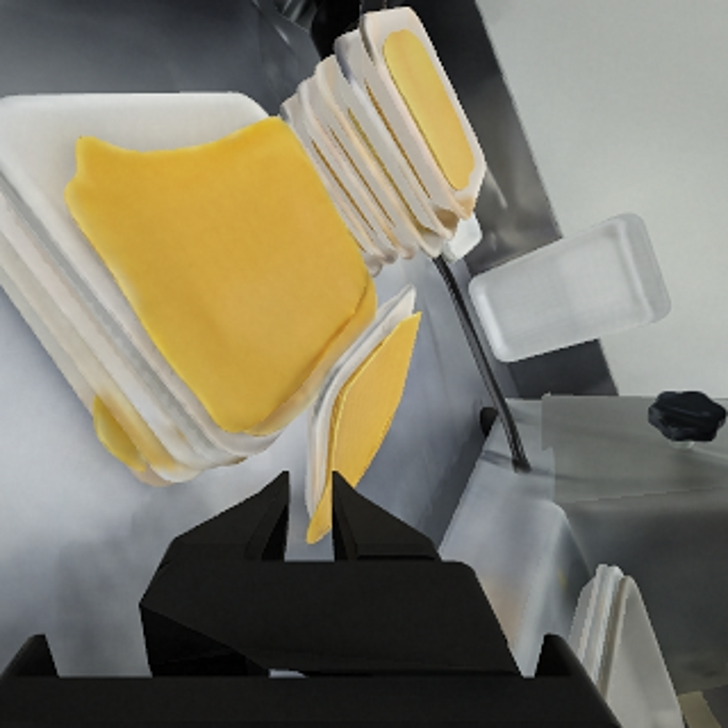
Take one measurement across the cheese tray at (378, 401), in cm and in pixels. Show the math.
Real span ≈ 14.1 cm
Opposite edges: (304, 495), (413, 304)
Span in pixels = √((413 − 304)² + (495 − 304)²) = 220 px
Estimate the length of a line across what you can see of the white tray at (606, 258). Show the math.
Real span ≈ 13.9 cm
Opposite edges: (552, 243), (584, 340)
Span in pixels = √((584 − 552)² + (340 − 243)²) = 102 px
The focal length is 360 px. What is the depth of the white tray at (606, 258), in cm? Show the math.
Distance = focal length × real span ÷ span in pixels = 360 × 13.9 ÷ 102 = 49.1 cm
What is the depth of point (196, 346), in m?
0.121
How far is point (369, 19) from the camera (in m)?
0.190
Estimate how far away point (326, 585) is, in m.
0.075
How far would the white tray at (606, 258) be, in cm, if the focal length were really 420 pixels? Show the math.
Distance = focal length × real span ÷ span in pixels = 420 × 13.9 ÷ 102 = 57.2 cm
